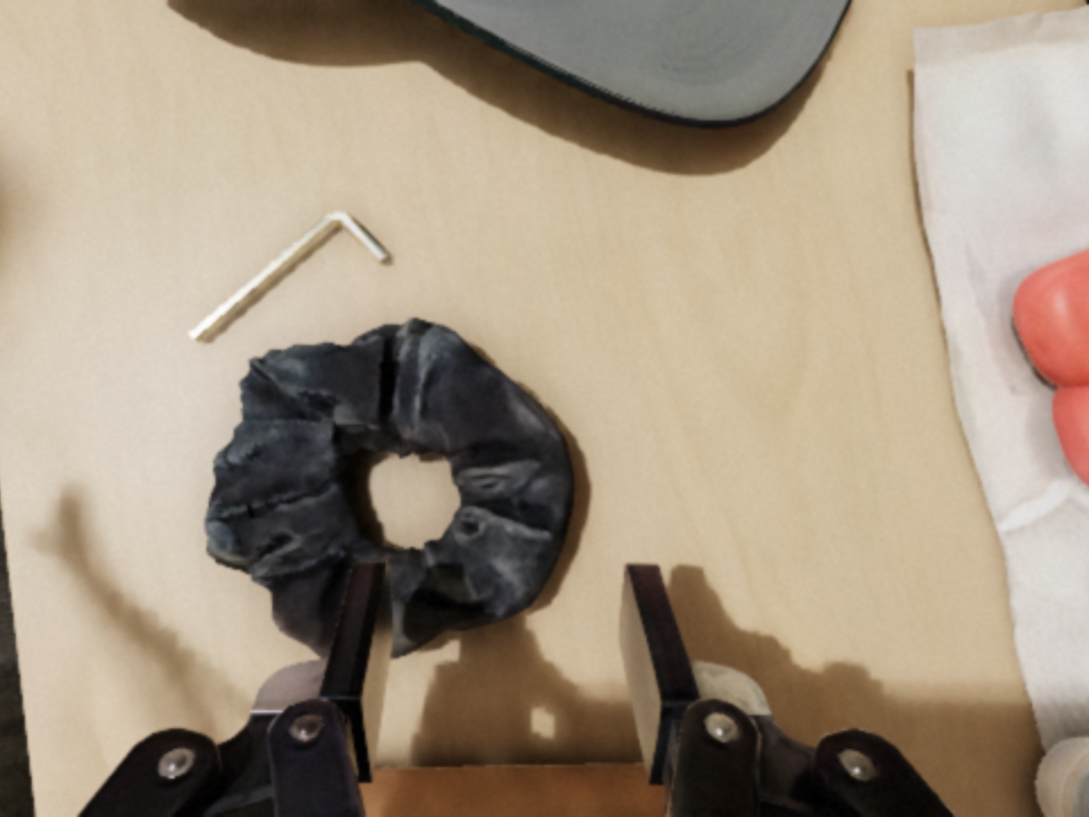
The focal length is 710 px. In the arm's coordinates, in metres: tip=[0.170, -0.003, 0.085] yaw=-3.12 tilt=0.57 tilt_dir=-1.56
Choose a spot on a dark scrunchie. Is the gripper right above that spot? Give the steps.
Dark scrunchie: pixel (391, 377)
Going straight down, the gripper lands at: (501, 576)
Gap right in the picture ≈ -0.030 m
Gap up in the picture ≈ 0.052 m
Picture right, in the arm's axes = (cos(yaw), sin(yaw)) = (cos(-3.12), sin(-3.12)) = (-1.000, -0.022)
Picture up, in the arm's axes = (-sin(yaw), cos(yaw)) = (0.022, -1.000)
Move = gap right × picture right + gap up × picture up = -0.030 × (-1.000, -0.022) + 0.052 × (0.022, -1.000) = (0.031, -0.051) m
New position = tip + move = (0.170, -0.003) + (0.031, -0.051) = (0.201, -0.054) m
Length of the move = √(0.031² + (-0.051)²) = 0.060 m
Lined up (within 0.02 m)? 0.060 ≥ 0.02, so no
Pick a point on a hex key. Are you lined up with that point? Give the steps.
Hex key: pixel (196, 334)
Going straight down, the gripper lands at: (501, 576)
Gap right in the picture ≈ -0.089 m
Gap up in the picture ≈ 0.066 m
Picture right, in the arm's axes = (cos(yaw), sin(yaw)) = (cos(-3.12), sin(-3.12)) = (-1.000, -0.022)
Picture up, in the arm's axes = (-sin(yaw), cos(yaw)) = (0.022, -1.000)
Move = gap right × picture right + gap up × picture up = -0.089 × (-1.000, -0.022) + 0.066 × (0.022, -1.000) = (0.090, -0.064) m
New position = tip + move = (0.170, -0.003) + (0.090, -0.064) = (0.260, -0.067) m
Length of the move = √(0.090² + (-0.064)²) = 0.110 m
Lined up (within 0.02 m)? 0.110 ≥ 0.02, so no
